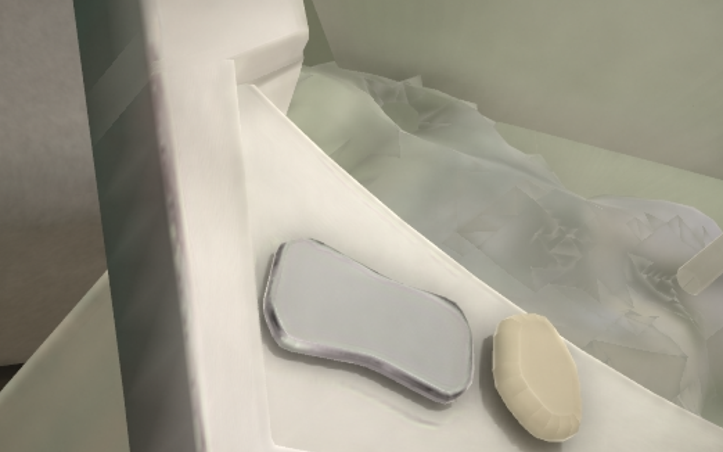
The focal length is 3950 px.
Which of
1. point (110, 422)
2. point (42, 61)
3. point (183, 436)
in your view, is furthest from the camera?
point (42, 61)

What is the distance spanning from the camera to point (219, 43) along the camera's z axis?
1100mm

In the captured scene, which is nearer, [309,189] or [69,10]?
[309,189]

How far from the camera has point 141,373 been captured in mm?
1055

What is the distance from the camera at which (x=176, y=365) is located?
103.8 centimetres

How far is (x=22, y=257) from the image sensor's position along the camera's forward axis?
1.868m

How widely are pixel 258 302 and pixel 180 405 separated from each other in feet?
0.188

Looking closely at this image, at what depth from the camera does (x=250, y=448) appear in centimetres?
102.6

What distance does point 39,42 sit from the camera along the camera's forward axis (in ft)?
6.125

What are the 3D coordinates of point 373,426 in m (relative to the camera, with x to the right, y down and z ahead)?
(0.003, 0.055, 1.077)

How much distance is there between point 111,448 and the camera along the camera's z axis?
148.4cm

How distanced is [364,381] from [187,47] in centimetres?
10.5

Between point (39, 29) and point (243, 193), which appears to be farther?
point (39, 29)

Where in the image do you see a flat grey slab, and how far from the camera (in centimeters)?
[308,273], 108.7 centimeters

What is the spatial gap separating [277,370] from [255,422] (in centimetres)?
4.0

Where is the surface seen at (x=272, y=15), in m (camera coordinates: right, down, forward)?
(-0.025, -0.059, 1.117)

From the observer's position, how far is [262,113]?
1121 mm

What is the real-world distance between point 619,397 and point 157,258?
15.4 centimetres
